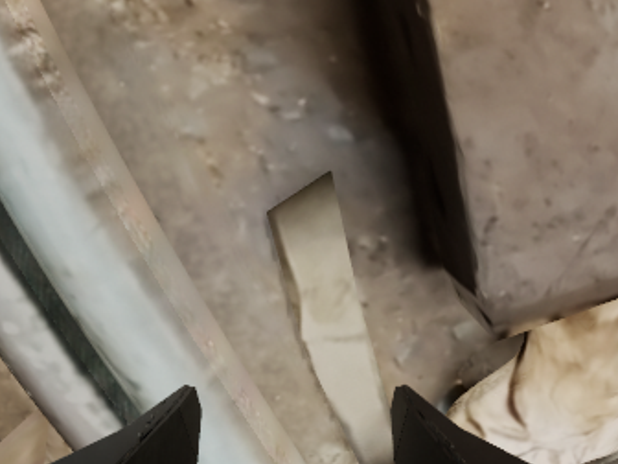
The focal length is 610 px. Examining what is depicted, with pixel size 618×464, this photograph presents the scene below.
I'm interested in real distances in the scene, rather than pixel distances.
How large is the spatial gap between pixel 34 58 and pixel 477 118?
0.486 ft

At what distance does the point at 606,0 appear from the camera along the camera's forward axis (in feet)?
0.614

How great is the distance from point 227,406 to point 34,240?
0.095m

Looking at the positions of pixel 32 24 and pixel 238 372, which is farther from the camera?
pixel 238 372

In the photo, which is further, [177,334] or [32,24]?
[177,334]

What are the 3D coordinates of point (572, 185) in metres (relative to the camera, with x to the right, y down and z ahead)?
(0.095, -0.018, 0.205)

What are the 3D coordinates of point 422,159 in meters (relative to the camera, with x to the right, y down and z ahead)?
(0.047, -0.031, 0.249)

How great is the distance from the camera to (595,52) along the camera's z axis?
19.2cm

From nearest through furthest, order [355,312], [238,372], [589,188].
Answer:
1. [589,188]
2. [238,372]
3. [355,312]

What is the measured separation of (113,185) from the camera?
7.92 inches

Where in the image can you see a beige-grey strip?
(308, 214)

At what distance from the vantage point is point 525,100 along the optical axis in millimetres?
194

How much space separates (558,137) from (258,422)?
0.158m

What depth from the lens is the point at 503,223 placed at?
205 mm

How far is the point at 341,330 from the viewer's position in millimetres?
264

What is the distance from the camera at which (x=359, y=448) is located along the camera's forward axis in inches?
11.17

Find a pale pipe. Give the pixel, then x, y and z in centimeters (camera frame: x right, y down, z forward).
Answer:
(8, 120), at (-9.8, -3.7, 18.0)

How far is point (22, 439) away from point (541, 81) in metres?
0.252

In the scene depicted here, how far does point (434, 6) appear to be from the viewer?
0.594 ft
